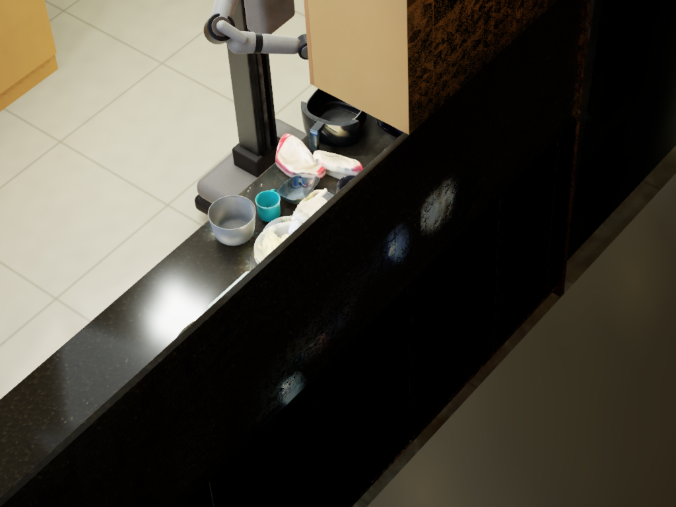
From where the picture was taken, the white oven mitt @ (288, 148) is about 4.93 m away.
The teal mug @ (270, 206) appears at a camera distance of 4.79 m.
The grey pot @ (234, 220) has a depth from the camera of 4.76 m.
The 3D distance between the spot at (353, 102) and the teal mug @ (270, 206) comes to 0.66 m.
